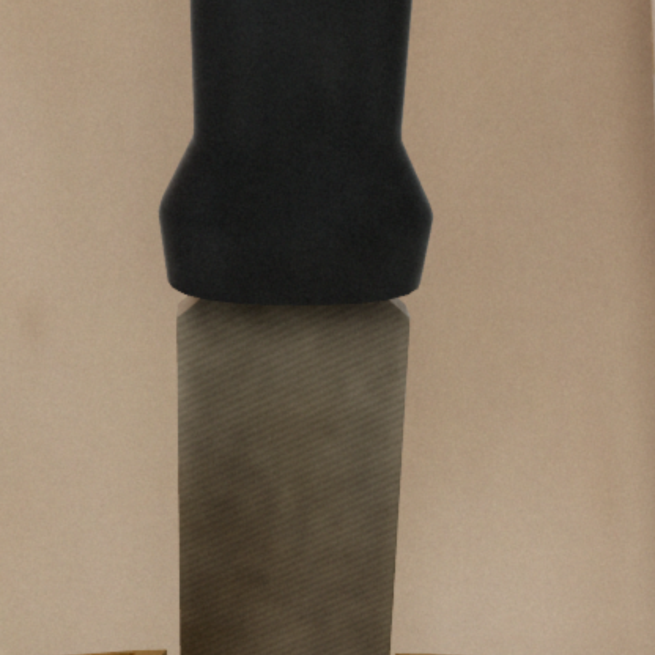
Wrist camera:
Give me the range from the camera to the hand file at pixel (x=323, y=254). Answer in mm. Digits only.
127
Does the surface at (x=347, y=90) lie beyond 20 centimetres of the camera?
No
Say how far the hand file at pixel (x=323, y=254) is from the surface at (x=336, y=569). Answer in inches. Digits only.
1.7
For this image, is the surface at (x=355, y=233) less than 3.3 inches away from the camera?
No
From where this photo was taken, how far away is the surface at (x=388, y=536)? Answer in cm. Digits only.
14.9
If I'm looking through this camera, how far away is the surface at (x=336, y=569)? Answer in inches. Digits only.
5.9
